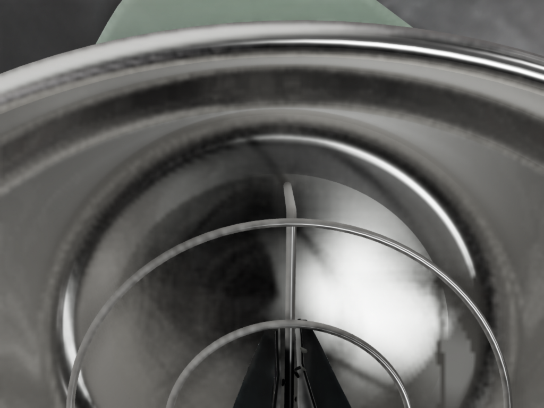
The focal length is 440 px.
Question: closest to cam between the wire steaming rack @ (290, 302) and pixel (82, 60)?
1. the wire steaming rack @ (290, 302) 2. pixel (82, 60)
Answer: 2. pixel (82, 60)

Question: closest to cam between pixel (304, 402) and pixel (275, 315)?
1. pixel (275, 315) 2. pixel (304, 402)
Answer: 2. pixel (304, 402)

Question: closest to cam between pixel (258, 193) and pixel (432, 267)?
1. pixel (432, 267) 2. pixel (258, 193)
Answer: 1. pixel (432, 267)

Question: closest to cam between pixel (543, 327) and pixel (7, 206)?
1. pixel (7, 206) 2. pixel (543, 327)
Answer: 1. pixel (7, 206)

